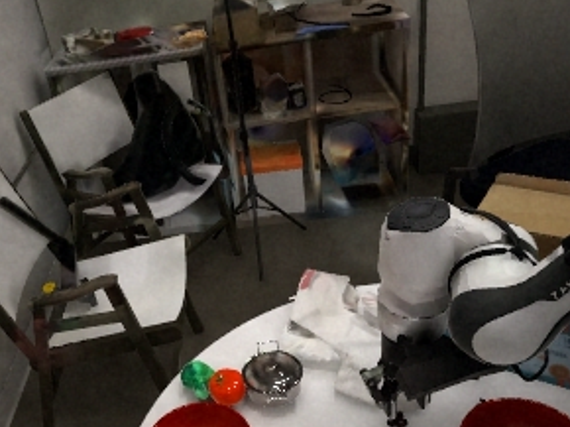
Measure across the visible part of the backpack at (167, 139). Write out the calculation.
Actual size ≈ 39.0 cm
Opposite edges: (154, 196), (178, 94)
Apparent size = √((178 - 154)² + (196 - 94)²) = 105 px
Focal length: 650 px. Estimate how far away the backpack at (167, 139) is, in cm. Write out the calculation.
Depth = focal length × actual size / apparent size = 650 × 39.0 / 105 = 241.4 cm
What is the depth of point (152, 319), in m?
1.783
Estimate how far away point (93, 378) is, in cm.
222.9
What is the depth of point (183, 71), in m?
2.523
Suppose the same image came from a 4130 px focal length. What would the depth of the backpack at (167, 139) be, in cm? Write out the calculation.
Depth = focal length × actual size / apparent size = 4130 × 39.0 / 105 = 1534.0 cm
